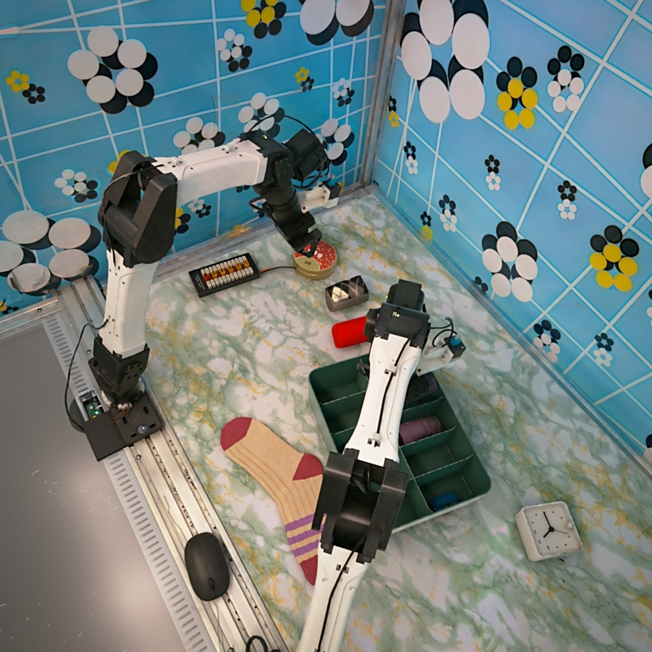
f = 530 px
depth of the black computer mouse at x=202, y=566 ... 0.821 metres.
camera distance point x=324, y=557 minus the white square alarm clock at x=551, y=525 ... -0.267 metres.
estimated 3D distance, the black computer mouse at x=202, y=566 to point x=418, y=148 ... 0.961 metres.
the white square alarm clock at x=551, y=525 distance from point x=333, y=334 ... 0.520 metres.
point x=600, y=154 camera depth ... 0.858 metres.
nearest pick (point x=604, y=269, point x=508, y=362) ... Point x=604, y=269.
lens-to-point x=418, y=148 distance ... 1.223 metres.
